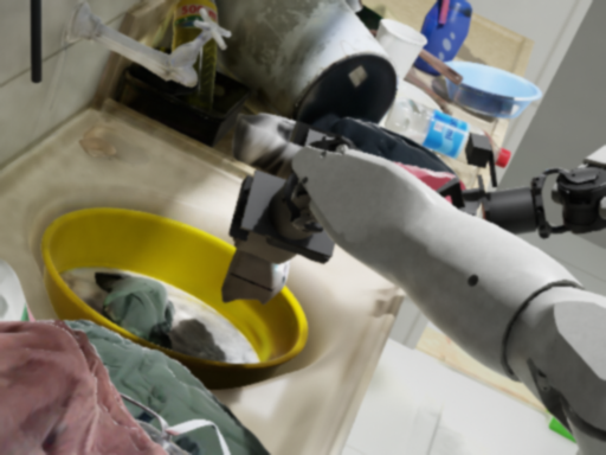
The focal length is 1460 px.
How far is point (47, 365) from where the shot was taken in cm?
105.3

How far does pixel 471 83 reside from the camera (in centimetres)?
279.7

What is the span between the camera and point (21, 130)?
1.722m

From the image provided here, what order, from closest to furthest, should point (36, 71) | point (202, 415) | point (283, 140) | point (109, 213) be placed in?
1. point (202, 415)
2. point (36, 71)
3. point (109, 213)
4. point (283, 140)

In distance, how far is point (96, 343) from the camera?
1.294 meters

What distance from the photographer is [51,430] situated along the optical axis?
102.5cm

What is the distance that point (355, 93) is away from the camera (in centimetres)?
212.4

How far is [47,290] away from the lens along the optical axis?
1.664 m

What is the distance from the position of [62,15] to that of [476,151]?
0.505 metres

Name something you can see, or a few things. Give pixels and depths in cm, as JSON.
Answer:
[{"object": "tap", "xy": [116, 40], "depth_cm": 170.7}, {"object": "black plastic tray", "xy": [169, 108], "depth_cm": 199.2}, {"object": "light blue plastic bowl", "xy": [516, 95], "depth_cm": 277.5}]

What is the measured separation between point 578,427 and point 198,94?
1096mm

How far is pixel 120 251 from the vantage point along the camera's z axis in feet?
6.079

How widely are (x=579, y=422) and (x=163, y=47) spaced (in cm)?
121.6

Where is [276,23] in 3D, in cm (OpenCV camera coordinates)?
(-3.8, -29.4, 211.2)

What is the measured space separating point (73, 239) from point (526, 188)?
1.815ft

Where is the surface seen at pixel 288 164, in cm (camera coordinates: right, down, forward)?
(-2.0, -8.7, 200.8)

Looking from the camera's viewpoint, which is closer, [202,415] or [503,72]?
[202,415]

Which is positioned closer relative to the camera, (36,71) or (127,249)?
(36,71)
